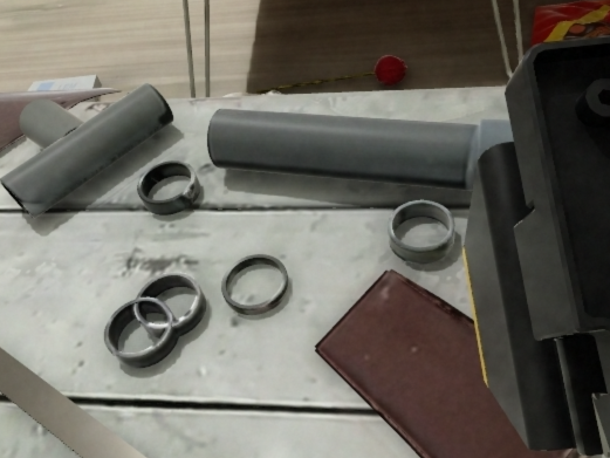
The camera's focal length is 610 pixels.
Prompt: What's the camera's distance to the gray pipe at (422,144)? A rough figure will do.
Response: Maybe 27 centimeters.

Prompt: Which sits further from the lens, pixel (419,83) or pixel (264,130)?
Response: Pixel (419,83), I'd say.

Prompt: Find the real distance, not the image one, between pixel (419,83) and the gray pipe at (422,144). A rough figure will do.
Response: Just about 59 centimeters.

